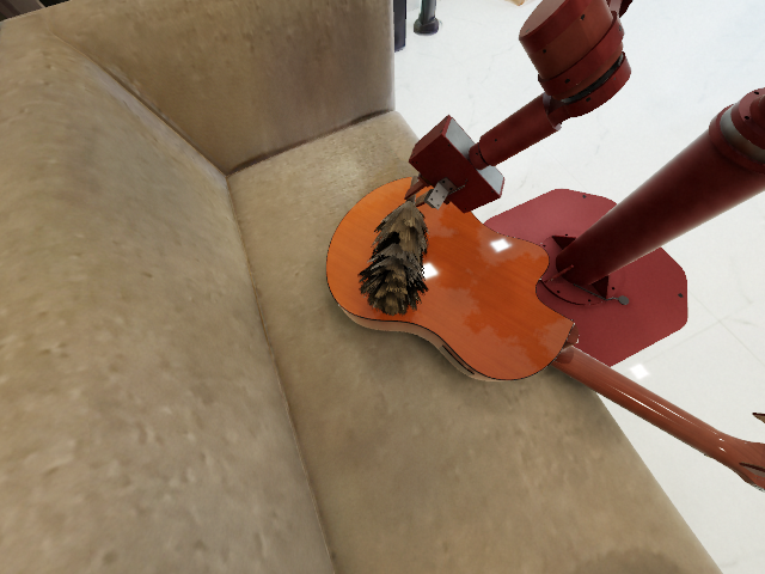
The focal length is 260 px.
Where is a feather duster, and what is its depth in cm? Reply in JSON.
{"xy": [393, 288], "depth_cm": 36.8}
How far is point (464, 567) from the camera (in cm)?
43.9
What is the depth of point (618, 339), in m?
0.735
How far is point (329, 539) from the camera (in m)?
0.460
